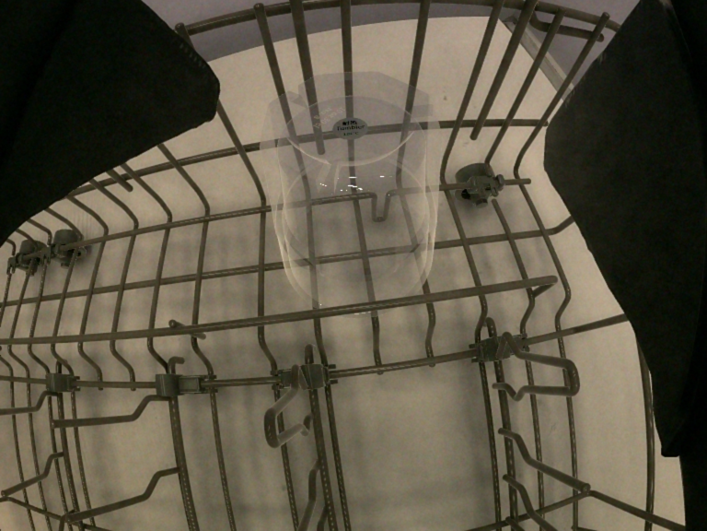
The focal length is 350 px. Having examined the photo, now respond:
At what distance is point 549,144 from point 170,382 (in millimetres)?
203

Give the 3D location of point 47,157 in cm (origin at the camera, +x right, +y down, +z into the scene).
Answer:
(-5.5, -1.9, 4.4)

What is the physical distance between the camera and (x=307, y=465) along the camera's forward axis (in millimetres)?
203

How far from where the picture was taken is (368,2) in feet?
0.33

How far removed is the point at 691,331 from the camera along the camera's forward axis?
21mm

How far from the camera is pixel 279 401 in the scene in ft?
0.37

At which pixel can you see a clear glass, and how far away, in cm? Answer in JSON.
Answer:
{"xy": [359, 185], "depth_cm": 10.4}

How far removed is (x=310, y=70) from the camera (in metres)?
0.13

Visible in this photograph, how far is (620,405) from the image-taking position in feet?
0.68

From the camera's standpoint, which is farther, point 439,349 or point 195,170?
point 195,170

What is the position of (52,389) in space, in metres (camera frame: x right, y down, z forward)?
(-0.201, 0.083, 0.165)

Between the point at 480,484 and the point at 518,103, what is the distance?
0.23 meters

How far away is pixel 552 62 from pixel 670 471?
45.4 centimetres

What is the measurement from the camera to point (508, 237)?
19.4 centimetres

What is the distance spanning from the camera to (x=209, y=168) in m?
0.27

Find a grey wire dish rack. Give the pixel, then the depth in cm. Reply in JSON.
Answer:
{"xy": [469, 182], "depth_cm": 21.5}

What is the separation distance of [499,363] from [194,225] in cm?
23.2

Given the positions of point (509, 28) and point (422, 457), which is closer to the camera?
point (422, 457)

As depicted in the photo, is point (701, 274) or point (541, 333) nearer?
point (701, 274)
